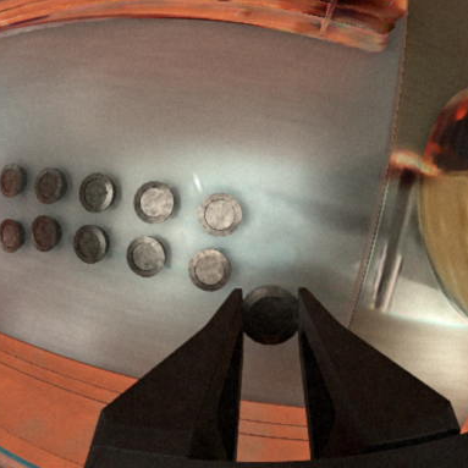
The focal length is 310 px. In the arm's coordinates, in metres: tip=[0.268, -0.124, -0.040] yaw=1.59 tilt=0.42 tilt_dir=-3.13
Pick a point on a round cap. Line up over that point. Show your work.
Round cap: at (210, 216)
Going straight down, the gripper lands at: (267, 268)
Gap right in the image ≈ -0.029 m
Gap up in the image ≈ 0.031 m
Image right, in the arm's axes = (cos(yaw), sin(yaw)) = (cos(1.59), sin(1.59)) = (-0.019, 1.000)
Image up, in the arm's axes = (-sin(yaw), cos(yaw)) = (-1.000, -0.019)
Move = gap right × image right + gap up × image up = -0.029 × (-0.019, 1.000) + 0.031 × (-1.000, -0.019) = (-0.030, -0.030) m
Goal = tip + move = (0.268, -0.124) + (-0.030, -0.030) = (0.238, -0.154) m
Length of the move = √((-0.030)² + (-0.030)²) = 0.042 m
Lined up before moving (within 0.02 m)? 0.042 ≥ 0.02, so no
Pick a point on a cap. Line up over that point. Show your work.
Cap: at (214, 275)
Going straight down, the gripper lands at: (267, 268)
Gap right in the image ≈ -0.029 m
Gap up in the image ≈ -0.001 m
Image right, in the arm's axes = (cos(yaw), sin(yaw)) = (cos(1.59), sin(1.59)) = (-0.019, 1.000)
Image up, in the arm's axes = (-sin(yaw), cos(yaw)) = (-1.000, -0.019)
Move = gap right × image right + gap up × image up = -0.029 × (-0.019, 1.000) + (-0.001) × (-1.000, -0.019) = (0.002, -0.029) m
Goal = tip + move = (0.268, -0.124) + (0.002, -0.029) = (0.270, -0.153) m
Length of the move = √(0.002² + (-0.029)²) = 0.029 m
Lined up before moving (within 0.02 m)? 0.029 ≥ 0.02, so no
